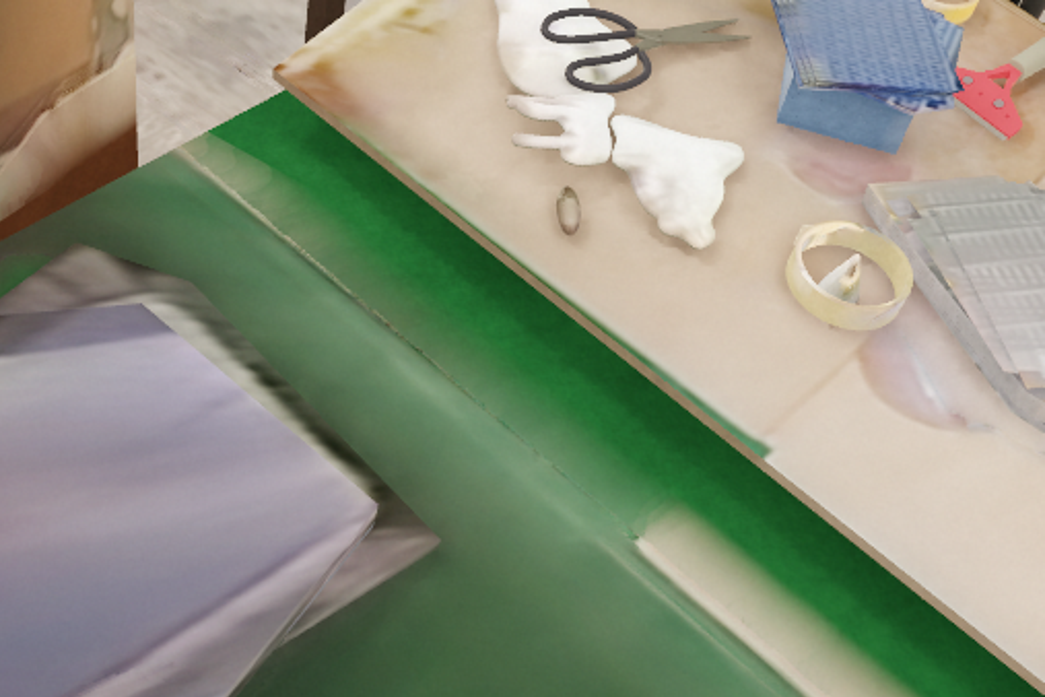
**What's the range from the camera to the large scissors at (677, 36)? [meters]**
1.41

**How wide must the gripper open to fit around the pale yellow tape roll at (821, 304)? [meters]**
0.10

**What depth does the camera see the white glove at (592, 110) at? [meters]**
1.34

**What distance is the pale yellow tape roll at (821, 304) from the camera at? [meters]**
1.25

